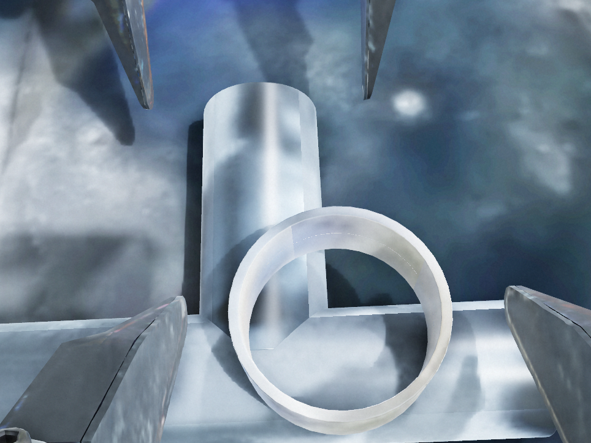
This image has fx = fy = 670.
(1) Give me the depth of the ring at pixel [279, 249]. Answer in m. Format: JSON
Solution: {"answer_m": 0.146}
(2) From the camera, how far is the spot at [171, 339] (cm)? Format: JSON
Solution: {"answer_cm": 12.2}
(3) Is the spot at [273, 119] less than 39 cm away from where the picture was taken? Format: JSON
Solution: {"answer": true}
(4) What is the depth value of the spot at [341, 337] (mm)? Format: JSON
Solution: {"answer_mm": 150}
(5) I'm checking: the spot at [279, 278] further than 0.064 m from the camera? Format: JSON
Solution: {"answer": true}
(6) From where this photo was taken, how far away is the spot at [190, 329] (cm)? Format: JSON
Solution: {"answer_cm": 15.4}
